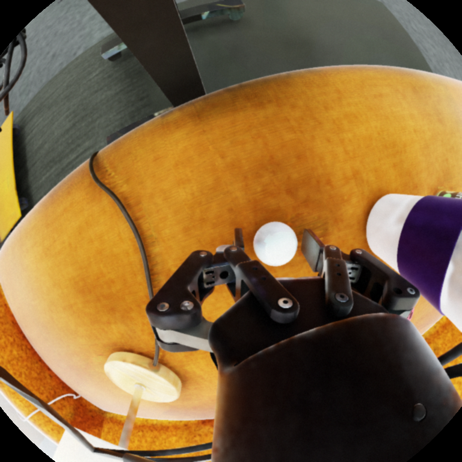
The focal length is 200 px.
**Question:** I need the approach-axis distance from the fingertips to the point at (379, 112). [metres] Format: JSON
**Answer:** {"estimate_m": 0.051}

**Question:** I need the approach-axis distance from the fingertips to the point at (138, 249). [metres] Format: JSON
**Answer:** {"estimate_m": 0.010}

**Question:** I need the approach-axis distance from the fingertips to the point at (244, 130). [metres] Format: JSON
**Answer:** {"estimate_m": 0.046}

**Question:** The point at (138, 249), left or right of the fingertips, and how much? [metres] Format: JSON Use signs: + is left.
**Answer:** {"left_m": 0.133}

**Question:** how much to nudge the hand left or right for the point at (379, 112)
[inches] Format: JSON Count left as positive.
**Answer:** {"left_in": -5.5}

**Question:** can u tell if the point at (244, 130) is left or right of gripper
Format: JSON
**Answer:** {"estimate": "left"}

